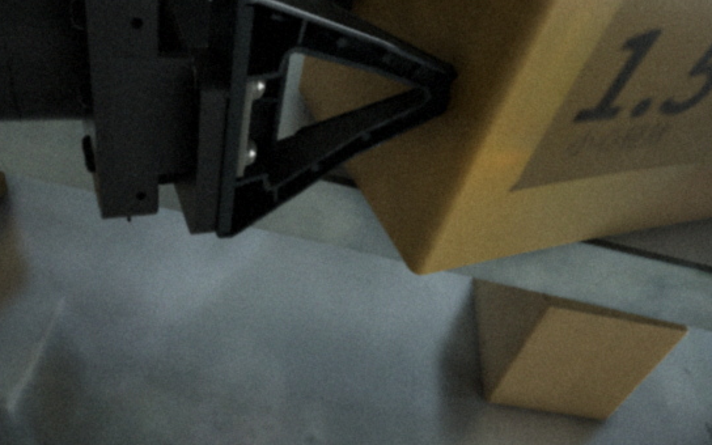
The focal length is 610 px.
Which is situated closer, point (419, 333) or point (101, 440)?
point (101, 440)

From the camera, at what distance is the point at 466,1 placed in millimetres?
175

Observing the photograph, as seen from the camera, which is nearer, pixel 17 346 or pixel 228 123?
pixel 228 123

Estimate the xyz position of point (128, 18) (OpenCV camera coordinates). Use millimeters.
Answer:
(-44, -40, 126)

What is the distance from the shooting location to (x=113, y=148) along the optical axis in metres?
0.144

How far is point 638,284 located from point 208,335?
0.495 m

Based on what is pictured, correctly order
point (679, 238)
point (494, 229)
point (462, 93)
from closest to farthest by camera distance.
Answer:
1. point (462, 93)
2. point (494, 229)
3. point (679, 238)

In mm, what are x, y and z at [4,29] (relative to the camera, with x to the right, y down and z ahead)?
(-77, -42, 142)

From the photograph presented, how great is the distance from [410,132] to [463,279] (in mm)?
618

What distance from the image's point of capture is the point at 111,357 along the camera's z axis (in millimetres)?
626

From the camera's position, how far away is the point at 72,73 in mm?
153

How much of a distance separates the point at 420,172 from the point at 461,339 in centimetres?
55.5

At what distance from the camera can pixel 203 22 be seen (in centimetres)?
22.5

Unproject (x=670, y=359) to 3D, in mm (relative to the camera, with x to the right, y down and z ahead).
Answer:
(418, 181, 776)

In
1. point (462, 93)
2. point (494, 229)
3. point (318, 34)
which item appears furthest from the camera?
point (494, 229)

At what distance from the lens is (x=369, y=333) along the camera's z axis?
71.1 cm

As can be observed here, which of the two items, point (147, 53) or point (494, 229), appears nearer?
point (147, 53)

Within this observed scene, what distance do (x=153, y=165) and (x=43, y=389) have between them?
20.81 inches

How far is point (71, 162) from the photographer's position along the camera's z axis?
0.874 feet

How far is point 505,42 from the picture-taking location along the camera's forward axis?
0.531 ft

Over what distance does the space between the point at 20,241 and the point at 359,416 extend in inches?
16.74

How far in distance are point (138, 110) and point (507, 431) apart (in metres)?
0.607

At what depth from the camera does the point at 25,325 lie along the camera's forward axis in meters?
0.635
